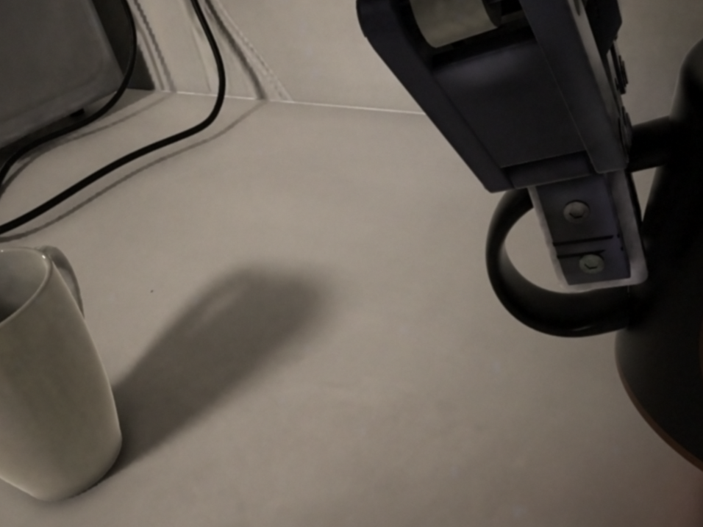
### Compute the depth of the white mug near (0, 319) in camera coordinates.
approx. 0.299 m

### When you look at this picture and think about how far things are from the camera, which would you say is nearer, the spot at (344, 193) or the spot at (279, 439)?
the spot at (279, 439)

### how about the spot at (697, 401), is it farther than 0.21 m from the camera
no

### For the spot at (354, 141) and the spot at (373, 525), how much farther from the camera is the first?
approx. 0.292 m

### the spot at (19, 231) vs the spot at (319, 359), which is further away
the spot at (19, 231)

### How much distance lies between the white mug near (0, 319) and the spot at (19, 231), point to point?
approx. 0.262 m

